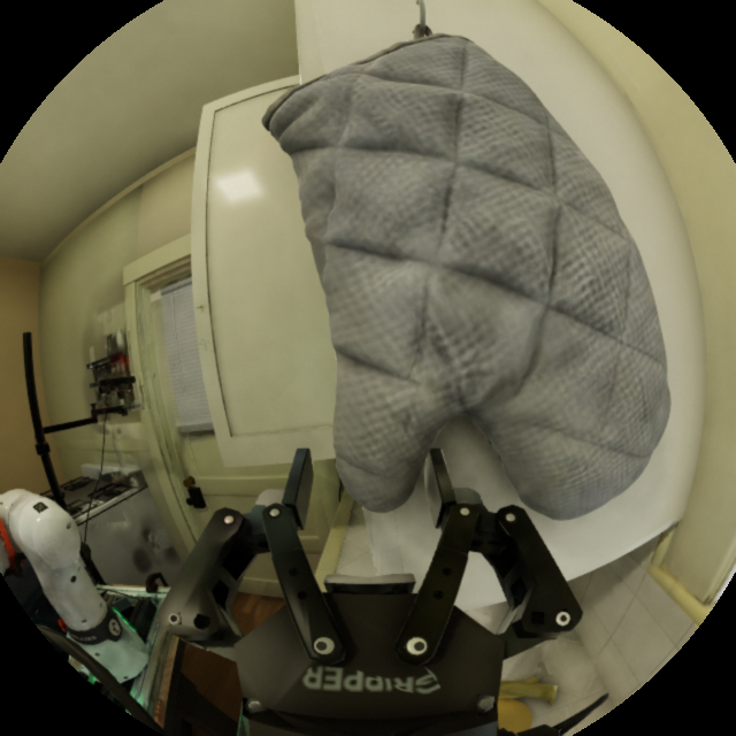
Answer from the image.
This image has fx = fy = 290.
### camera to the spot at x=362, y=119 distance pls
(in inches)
Approximately 3.7 inches.

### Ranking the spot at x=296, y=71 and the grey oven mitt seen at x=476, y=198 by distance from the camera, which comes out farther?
The spot at x=296, y=71 is more distant.

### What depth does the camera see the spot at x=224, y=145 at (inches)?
21.7 inches, roughly.

